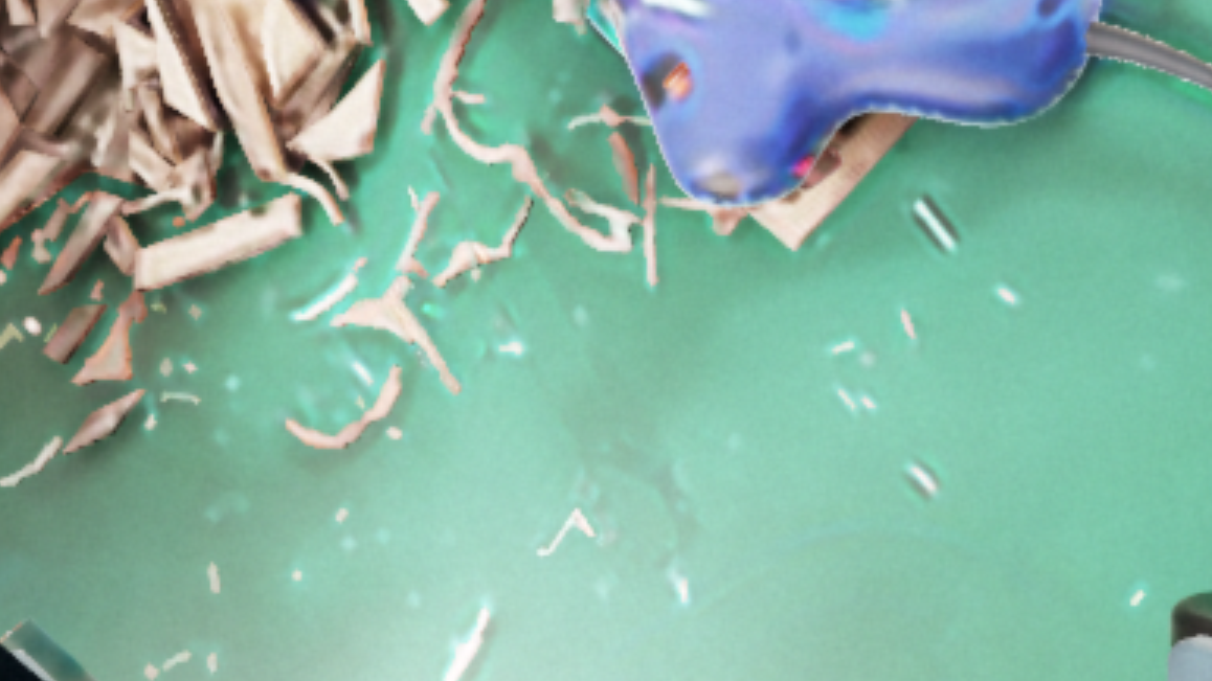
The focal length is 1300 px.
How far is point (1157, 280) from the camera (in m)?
0.301
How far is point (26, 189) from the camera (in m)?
0.400
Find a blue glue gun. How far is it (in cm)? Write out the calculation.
Pixel: (704, 61)
Edges: (612, 22), (1055, 103)
Apparent size = √((1055 - 612)² + (103 - 22)²) = 450 px
Actual size ≈ 10.7 cm
Depth = focal length × actual size / apparent size = 1300 × 10.7 / 450 = 30.9 cm
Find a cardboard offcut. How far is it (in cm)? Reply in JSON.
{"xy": [281, 218], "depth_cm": 37.5}
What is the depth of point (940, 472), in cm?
31.1
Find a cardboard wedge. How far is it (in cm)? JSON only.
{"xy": [334, 145], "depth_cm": 37.1}
